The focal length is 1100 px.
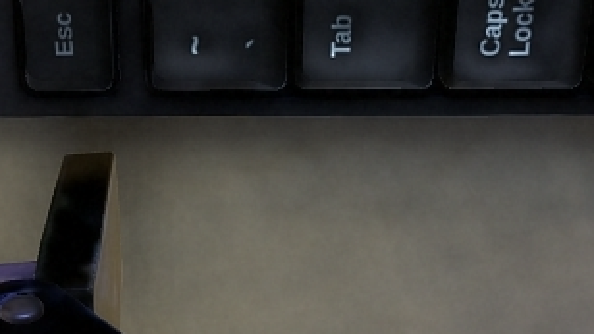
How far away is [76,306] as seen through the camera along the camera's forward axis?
0.370ft

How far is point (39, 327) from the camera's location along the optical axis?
109mm

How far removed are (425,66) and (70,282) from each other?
55 mm

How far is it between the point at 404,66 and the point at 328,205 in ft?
0.131

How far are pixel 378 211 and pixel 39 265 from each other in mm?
69

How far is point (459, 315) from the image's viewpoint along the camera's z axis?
0.617ft

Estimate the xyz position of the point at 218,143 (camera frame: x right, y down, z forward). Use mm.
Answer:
(-12, -4, 172)

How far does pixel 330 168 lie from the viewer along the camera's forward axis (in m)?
0.175

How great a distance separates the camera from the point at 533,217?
181 mm

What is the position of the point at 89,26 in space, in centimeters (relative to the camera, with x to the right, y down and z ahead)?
(-2.7, -1.8, 13.9)

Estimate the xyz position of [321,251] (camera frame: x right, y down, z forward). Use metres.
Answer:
(0.004, 0.014, 0.181)

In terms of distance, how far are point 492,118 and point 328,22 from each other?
4.2 cm

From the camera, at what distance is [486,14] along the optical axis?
141 millimetres

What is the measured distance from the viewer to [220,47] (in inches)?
5.55

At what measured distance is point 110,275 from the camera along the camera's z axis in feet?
0.460

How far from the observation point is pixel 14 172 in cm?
17.1
